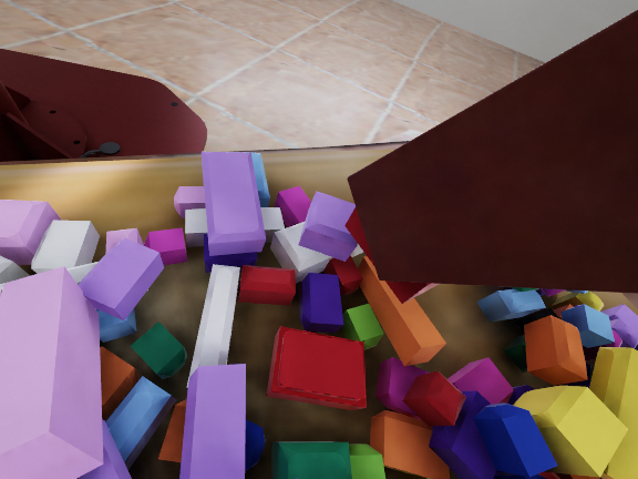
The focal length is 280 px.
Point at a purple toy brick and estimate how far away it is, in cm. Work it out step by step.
Pixel: (321, 292)
Edge pixels: (321, 274), (321, 332)
Apparent size = 332 - 274 = 58 px
Actual size ≈ 1.8 cm
Depth = focal length * actual size / apparent size = 280 * 1.8 / 58 = 8.7 cm
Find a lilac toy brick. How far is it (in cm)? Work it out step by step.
Pixel: (213, 440)
Edge pixels: (185, 420), (245, 422)
Apparent size = sqrt((245 - 185)^2 + (422 - 420)^2) = 60 px
Actual size ≈ 1.2 cm
Depth = focal length * actual size / apparent size = 280 * 1.2 / 60 = 5.6 cm
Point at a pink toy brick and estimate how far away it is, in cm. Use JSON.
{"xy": [41, 370], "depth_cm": 4.0}
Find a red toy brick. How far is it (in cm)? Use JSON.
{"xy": [426, 394], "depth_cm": 6.5}
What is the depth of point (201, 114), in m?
0.930
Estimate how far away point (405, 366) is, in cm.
7.7
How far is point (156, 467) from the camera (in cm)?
6.2
